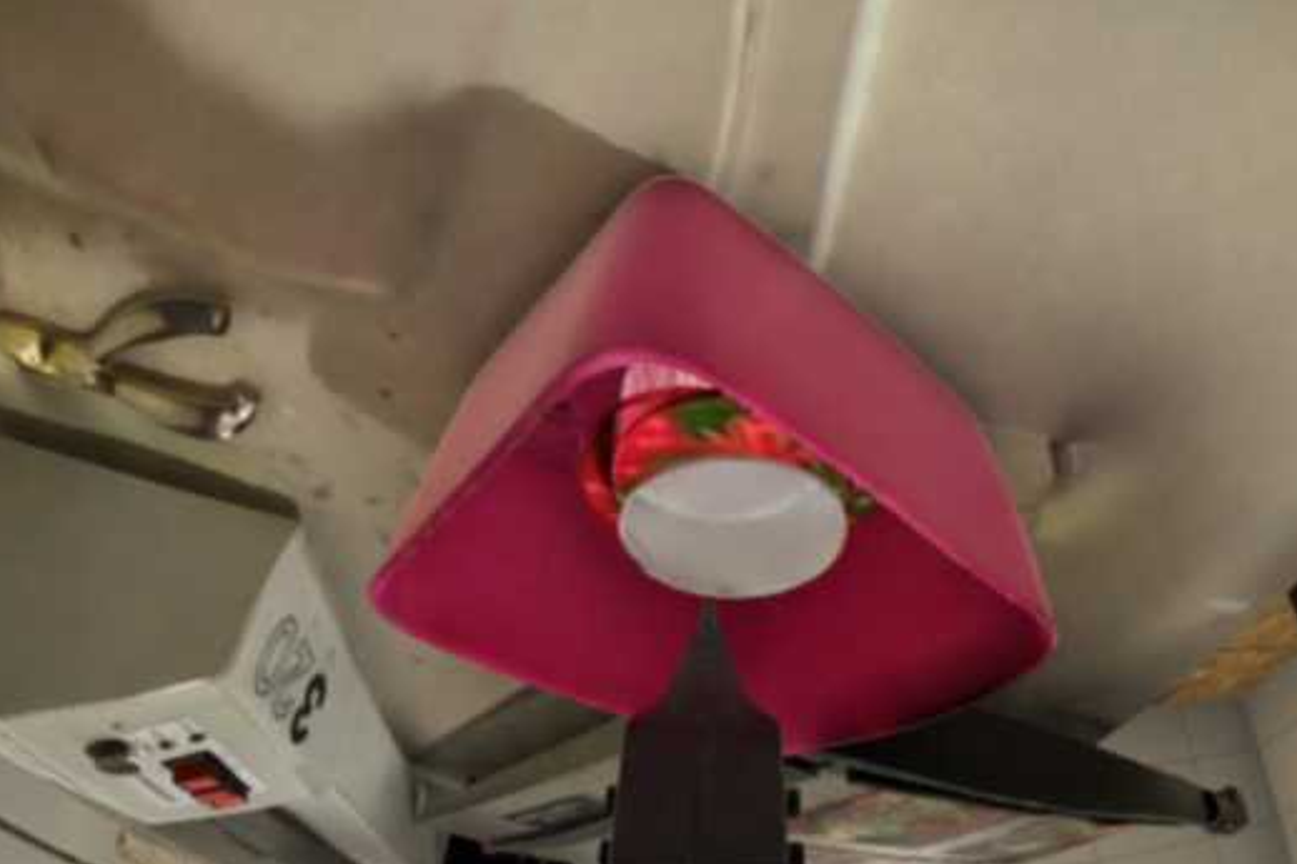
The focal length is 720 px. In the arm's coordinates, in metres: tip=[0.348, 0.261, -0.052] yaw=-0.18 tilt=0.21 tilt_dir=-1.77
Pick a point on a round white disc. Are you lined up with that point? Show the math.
Round white disc: pixel (694, 527)
Spot straight below the gripper: (713, 511)
Error right in the picture ≈ -0.004 m
Error up in the picture ≈ -0.006 m
Picture right, in the arm's axes = (cos(yaw), sin(yaw)) = (cos(-0.18), sin(-0.18)) = (0.984, -0.179)
Picture up, in the arm's axes = (-sin(yaw), cos(yaw)) = (0.179, 0.984)
Move = error right * picture right + error up * picture up = -0.004 * (0.984, -0.179) + (-0.006) * (0.179, 0.984) = (-0.005, -0.005) m
New position = tip + move = (0.348, 0.261) + (-0.005, -0.005) = (0.343, 0.256) m
Length of the move = sqrt((-0.005)^2 + (-0.005)^2) = 0.007 m
Lined up (within 0.02 m)? 0.007 < 0.02, so yes
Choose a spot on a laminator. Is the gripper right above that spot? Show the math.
Laminator: pixel (181, 614)
Spot straight below the gripper: (713, 511)
Error right in the picture ≈ -0.162 m
Error up in the picture ≈ -0.035 m
Picture right, in the arm's axes = (cos(yaw), sin(yaw)) = (cos(-0.18), sin(-0.18)) = (0.984, -0.179)
Picture up, in the arm's axes = (-sin(yaw), cos(yaw)) = (0.179, 0.984)
Move = error right * picture right + error up * picture up = -0.162 * (0.984, -0.179) + (-0.035) * (0.179, 0.984) = (-0.166, -0.005) m
New position = tip + move = (0.348, 0.261) + (-0.166, -0.005) = (0.182, 0.256) m
Length of the move = sqrt((-0.166)^2 + (-0.005)^2) = 0.166 m
Lined up (within 0.02 m)? 0.166 >= 0.02, so no
